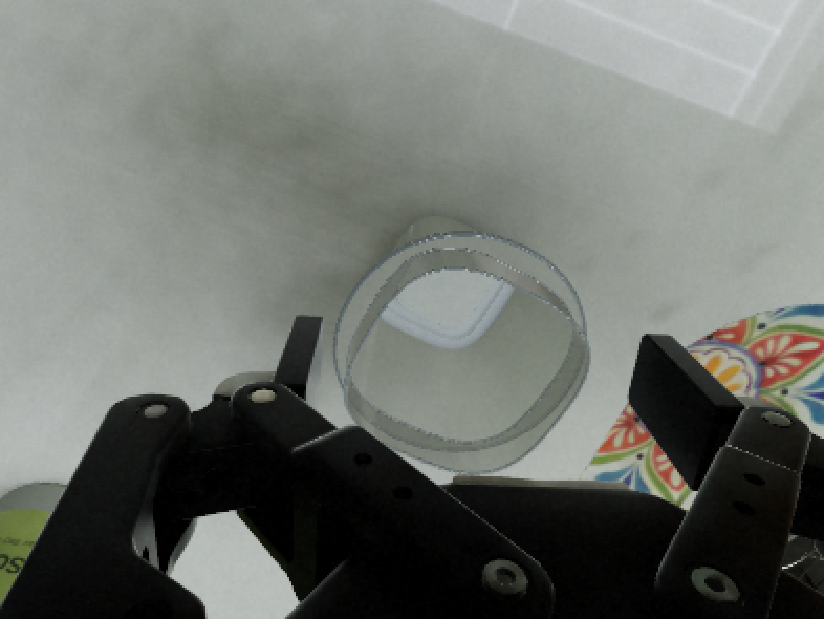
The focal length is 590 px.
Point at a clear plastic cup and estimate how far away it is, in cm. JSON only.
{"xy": [447, 391], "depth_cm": 21.0}
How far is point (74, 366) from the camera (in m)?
0.238
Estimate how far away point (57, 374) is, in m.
0.239
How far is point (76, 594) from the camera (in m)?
0.069
